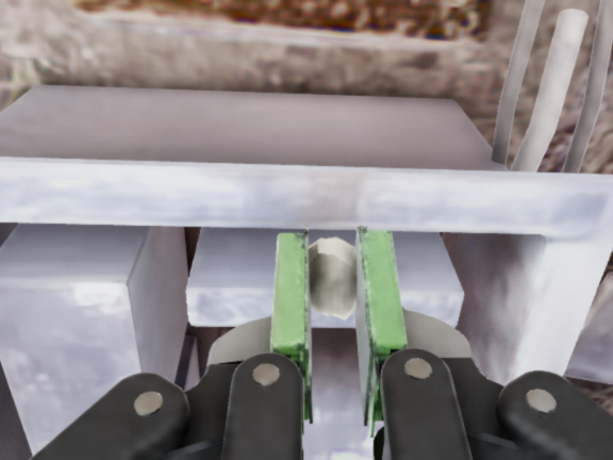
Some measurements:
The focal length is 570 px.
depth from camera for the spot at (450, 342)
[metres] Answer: The depth is 0.106 m.
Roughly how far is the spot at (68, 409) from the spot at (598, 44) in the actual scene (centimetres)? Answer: They're about 22.9 cm apart.
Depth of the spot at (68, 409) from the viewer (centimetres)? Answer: Roughly 21.2 cm.
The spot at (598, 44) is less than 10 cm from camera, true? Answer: No.
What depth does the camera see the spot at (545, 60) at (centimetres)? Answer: I'd say 26.4 cm.
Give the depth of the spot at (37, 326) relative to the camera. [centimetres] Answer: Its depth is about 19.0 cm.
